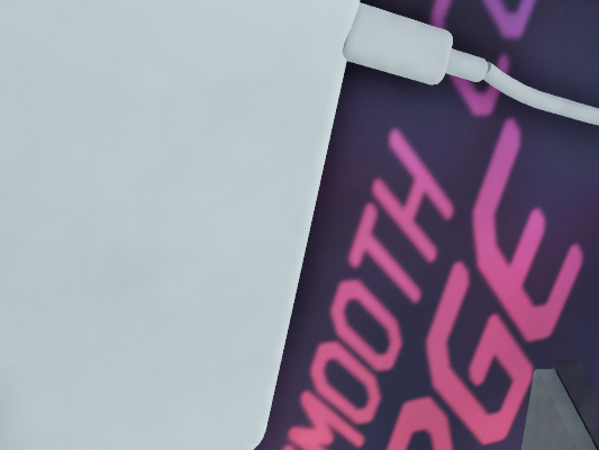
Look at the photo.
point column 220, row 115 camera distance (cm) = 14.8
Euclidean distance point column 178, row 354 to the white charging cable @ column 528, row 92 (cm) = 9.6
the white charging cable @ column 528, row 92 camera distance (cm) = 16.9
point column 220, row 115 / point column 537, row 51 distance (cm) = 7.5
depth reading for point column 80, row 336 (cm) = 16.0
depth to point column 178, row 354 (cm) = 16.9
point-to-point distance point column 314, row 160–point column 184, row 232 (cm) = 3.0
